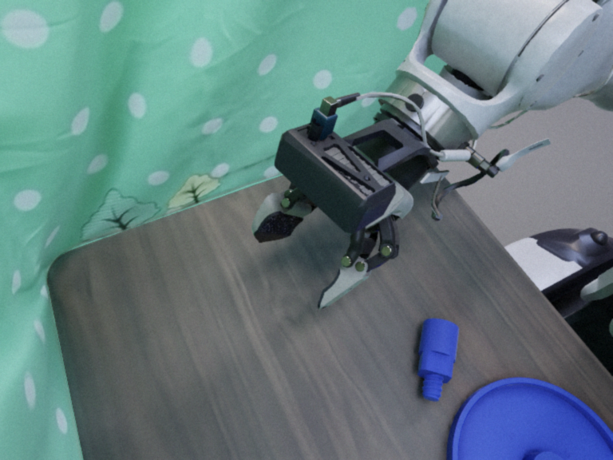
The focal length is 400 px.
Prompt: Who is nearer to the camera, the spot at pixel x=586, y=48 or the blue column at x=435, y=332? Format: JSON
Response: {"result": "spot at pixel x=586, y=48"}

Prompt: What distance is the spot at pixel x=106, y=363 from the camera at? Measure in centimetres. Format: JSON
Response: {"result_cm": 48.1}

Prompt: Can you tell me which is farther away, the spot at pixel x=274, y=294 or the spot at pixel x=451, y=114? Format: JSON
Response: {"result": "spot at pixel x=274, y=294"}

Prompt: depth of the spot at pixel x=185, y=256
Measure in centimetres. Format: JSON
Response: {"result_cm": 56.0}

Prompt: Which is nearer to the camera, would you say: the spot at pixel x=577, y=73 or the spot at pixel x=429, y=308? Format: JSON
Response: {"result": "spot at pixel x=577, y=73"}

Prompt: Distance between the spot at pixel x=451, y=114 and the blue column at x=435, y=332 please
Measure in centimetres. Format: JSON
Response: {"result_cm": 29.4}

